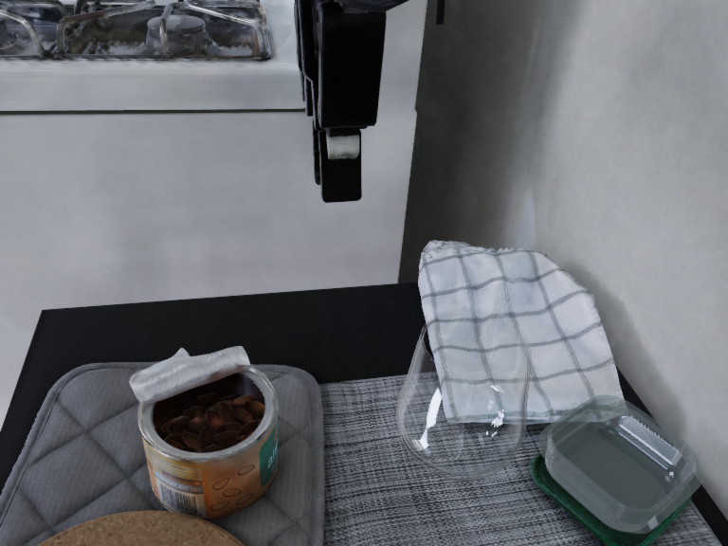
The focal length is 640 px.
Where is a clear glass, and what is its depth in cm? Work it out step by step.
Pixel: (455, 391)
Edge pixels: (456, 480), (469, 308)
Size in the image = sqrt((469 - 456)**2 + (480 - 308)**2) = 172 px
True size ~ 11.4 cm
Distance = focal length * true size / size in the image = 640 * 11.4 / 172 = 42.4 cm
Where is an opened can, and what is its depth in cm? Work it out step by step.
Pixel: (254, 471)
Edge pixels: (196, 356), (230, 515)
Size in the image = sqrt((230 - 196)**2 + (515 - 356)**2) = 163 px
True size ~ 10.3 cm
Distance = focal length * true size / size in the image = 640 * 10.3 / 163 = 40.4 cm
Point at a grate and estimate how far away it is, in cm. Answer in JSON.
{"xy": [27, 23], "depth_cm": 63.3}
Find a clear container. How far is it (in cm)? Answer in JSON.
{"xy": [641, 460], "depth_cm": 46.7}
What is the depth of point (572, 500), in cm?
43.9
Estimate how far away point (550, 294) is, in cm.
58.8
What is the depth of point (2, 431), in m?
0.470
